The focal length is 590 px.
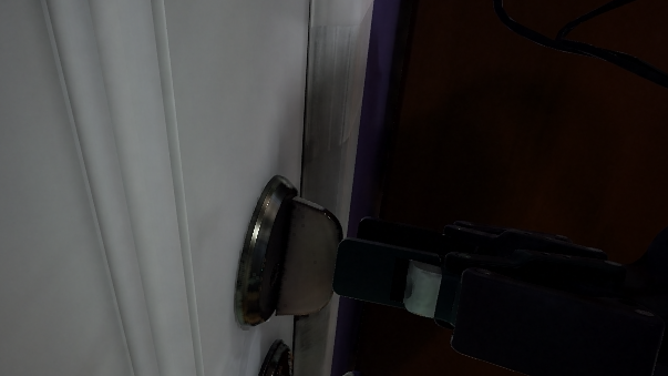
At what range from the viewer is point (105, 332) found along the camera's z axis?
0.533 feet

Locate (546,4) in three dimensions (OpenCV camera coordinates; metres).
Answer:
(0.200, -0.172, 0.559)

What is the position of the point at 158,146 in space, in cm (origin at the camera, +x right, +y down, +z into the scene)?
(-4.1, -1.0, 14.0)

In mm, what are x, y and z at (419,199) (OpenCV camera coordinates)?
(105, 14, 733)

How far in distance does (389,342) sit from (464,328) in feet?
2.458

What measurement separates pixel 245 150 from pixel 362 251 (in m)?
0.058

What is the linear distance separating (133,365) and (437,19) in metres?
0.494

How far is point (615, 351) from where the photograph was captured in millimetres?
170

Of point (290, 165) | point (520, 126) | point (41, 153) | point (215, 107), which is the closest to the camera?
point (41, 153)

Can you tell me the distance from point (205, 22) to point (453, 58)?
0.503 meters

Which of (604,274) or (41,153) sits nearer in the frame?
(41,153)

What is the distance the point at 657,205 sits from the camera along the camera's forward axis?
2.165 feet

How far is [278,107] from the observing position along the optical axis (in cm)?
22.7

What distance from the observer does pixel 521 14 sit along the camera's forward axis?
570mm

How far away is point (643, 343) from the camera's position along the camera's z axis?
6.57 inches

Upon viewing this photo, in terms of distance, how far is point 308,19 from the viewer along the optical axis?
0.804 feet

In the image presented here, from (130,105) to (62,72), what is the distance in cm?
1.5

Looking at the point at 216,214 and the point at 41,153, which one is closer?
the point at 41,153

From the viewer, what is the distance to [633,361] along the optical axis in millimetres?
168

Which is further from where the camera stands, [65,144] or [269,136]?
[269,136]

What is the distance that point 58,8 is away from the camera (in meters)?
0.112

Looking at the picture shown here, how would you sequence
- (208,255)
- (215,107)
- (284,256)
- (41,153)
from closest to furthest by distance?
(41,153) < (215,107) < (208,255) < (284,256)

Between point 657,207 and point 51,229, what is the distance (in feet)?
2.233
